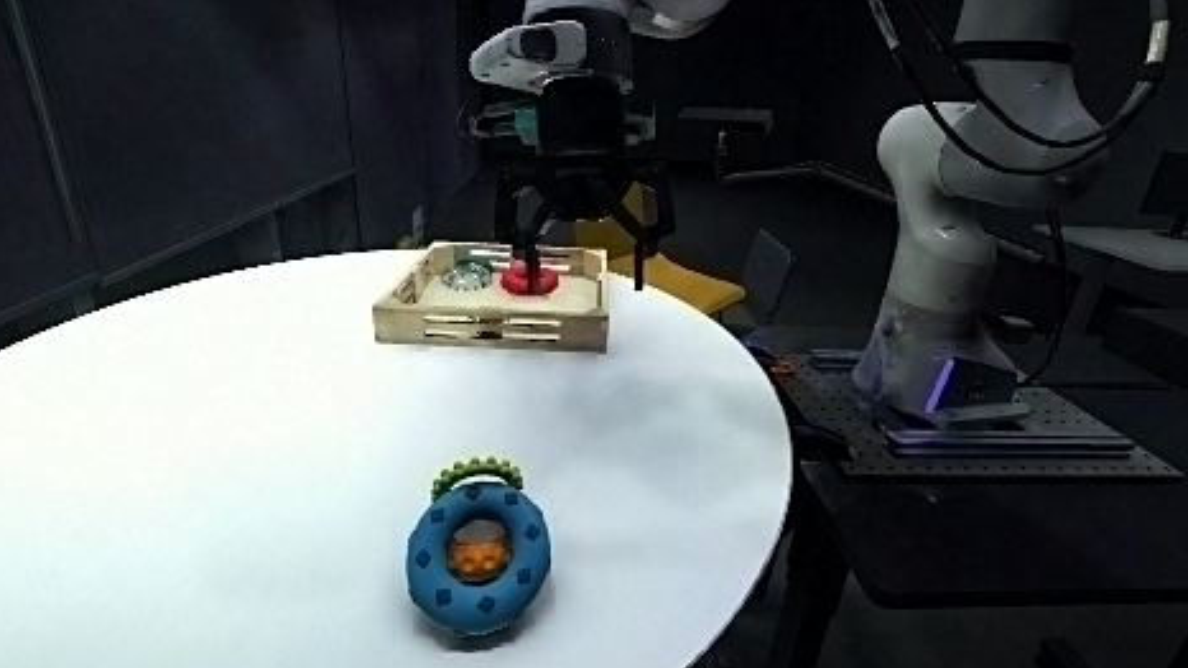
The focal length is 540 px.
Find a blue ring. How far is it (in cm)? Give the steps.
Pixel: (531, 531)
Edge pixels: (405, 558), (550, 558)
Size in pixels = 550 − 405 = 145 px
Actual size ≈ 9.4 cm
Distance = focal length × actual size / size in pixels = 540 × 9.4 / 145 = 35.0 cm
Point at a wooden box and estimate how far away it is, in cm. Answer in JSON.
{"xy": [585, 299], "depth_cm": 87.1}
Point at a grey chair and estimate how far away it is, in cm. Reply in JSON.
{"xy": [776, 261], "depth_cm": 218.9}
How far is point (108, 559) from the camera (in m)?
0.388
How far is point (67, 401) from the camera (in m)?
0.557
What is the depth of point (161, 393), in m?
0.578
